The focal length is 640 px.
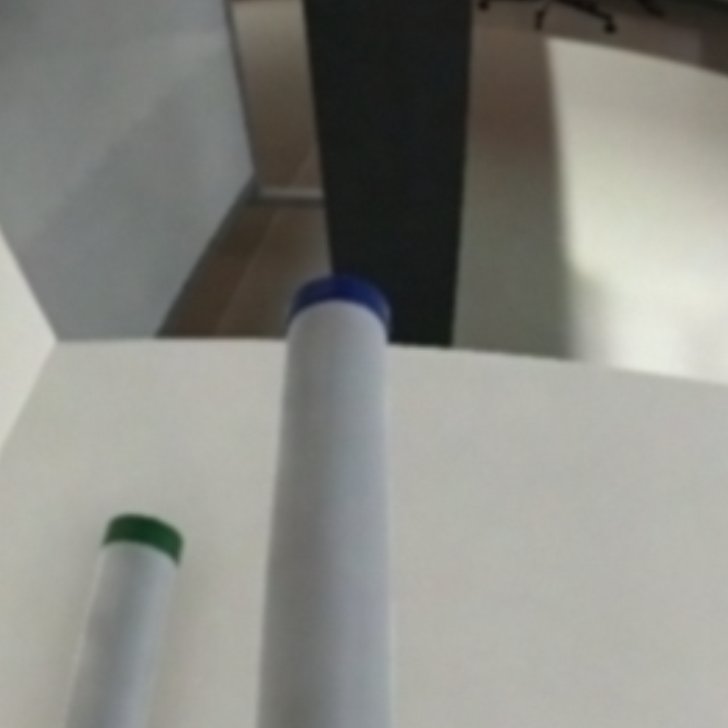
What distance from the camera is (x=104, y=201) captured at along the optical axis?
777mm

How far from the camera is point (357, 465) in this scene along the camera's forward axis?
86 millimetres

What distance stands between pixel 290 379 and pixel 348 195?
57.2 cm

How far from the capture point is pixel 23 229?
0.625 meters

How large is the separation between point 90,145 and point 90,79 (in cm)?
8.8

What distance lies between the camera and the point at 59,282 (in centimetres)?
70.2

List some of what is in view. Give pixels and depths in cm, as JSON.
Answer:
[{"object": "blue-capped marker", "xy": [312, 601], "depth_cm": 7.1}, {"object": "green-capped marker", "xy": [123, 579], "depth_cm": 12.2}]

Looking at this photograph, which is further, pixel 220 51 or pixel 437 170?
pixel 220 51

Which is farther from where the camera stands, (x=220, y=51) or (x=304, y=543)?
(x=220, y=51)

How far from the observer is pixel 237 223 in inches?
57.39

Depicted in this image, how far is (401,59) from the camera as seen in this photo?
531 millimetres

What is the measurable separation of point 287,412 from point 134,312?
2.812ft

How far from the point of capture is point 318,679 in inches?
2.54

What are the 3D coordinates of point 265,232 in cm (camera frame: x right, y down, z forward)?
(-21.8, -30.4, 142.3)

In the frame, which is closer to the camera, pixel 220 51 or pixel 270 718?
pixel 270 718

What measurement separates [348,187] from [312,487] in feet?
1.932

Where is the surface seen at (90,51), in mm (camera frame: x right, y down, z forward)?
(-325, -409, 690)

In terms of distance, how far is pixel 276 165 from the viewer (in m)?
1.648
